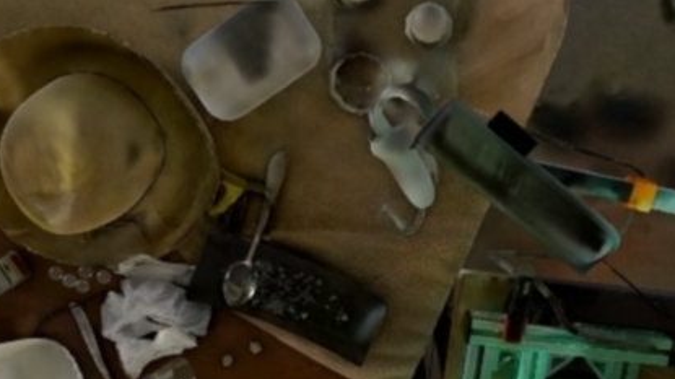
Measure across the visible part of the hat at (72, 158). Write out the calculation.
Actual size ≈ 30.5 cm
Opposite edges: (0, 230), (162, 69)
Size in pixels = sqrt((162 - 0)^2 + (230 - 69)^2) = 228 px
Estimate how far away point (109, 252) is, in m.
0.956
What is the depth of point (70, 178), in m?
0.802
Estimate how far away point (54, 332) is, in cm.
100.4
